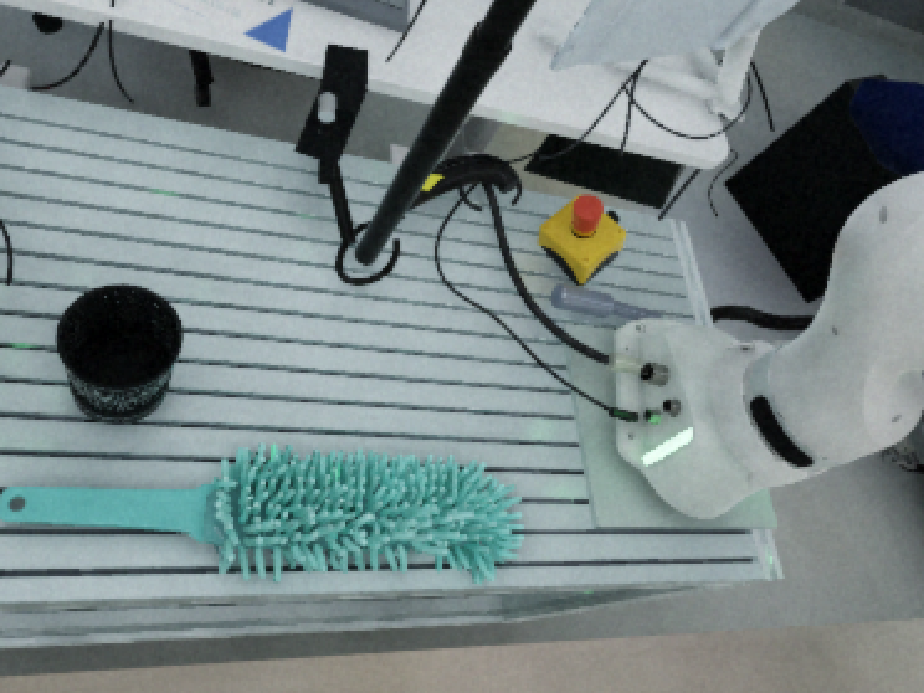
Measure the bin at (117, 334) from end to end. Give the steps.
True size ~ 8.6 cm
Endpoints: (65, 369), (183, 334)
Size in pixels = sqrt((183 - 65)**2 + (369 - 334)**2) = 123 px
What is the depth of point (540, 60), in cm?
85.9
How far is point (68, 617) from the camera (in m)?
0.971
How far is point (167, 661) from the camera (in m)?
1.116
